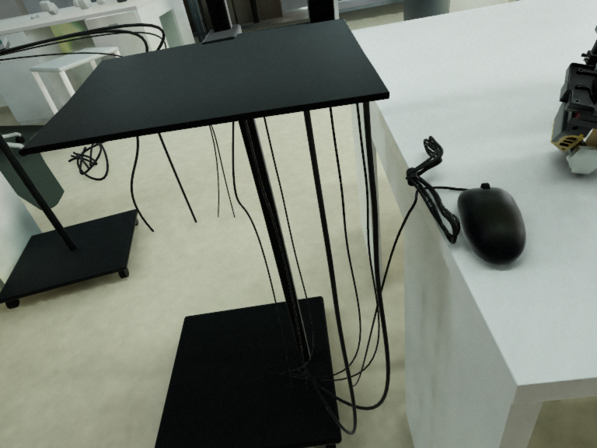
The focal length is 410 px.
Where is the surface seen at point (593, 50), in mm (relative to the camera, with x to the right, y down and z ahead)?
(340, -199, 468)

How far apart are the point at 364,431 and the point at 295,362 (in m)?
0.244

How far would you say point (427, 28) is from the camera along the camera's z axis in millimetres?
1124

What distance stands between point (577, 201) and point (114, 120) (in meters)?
0.493

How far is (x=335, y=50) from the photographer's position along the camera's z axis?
47.9 centimetres

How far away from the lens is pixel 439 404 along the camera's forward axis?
601mm

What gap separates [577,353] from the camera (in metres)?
0.298

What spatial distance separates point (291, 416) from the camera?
0.998 m

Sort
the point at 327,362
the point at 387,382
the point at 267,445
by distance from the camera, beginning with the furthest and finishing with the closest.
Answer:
the point at 327,362
the point at 267,445
the point at 387,382

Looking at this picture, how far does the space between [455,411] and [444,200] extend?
26.9cm

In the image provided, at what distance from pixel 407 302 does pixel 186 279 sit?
1.051 m

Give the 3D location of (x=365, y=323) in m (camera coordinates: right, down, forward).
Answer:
(0.212, 0.315, 1.280)

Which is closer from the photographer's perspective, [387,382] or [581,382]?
[581,382]

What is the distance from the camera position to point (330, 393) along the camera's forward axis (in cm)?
99.1

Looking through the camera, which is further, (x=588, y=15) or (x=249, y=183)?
(x=249, y=183)

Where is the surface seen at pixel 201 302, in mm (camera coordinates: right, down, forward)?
(-351, 286, 1473)

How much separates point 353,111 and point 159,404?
1067 mm

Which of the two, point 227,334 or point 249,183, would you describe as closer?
point 227,334

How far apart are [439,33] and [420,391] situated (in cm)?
87.4

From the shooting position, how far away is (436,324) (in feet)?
1.799

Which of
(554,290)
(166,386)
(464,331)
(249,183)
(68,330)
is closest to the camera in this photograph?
(554,290)

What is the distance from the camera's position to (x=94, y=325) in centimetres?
146.8

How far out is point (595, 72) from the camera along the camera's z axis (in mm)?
434
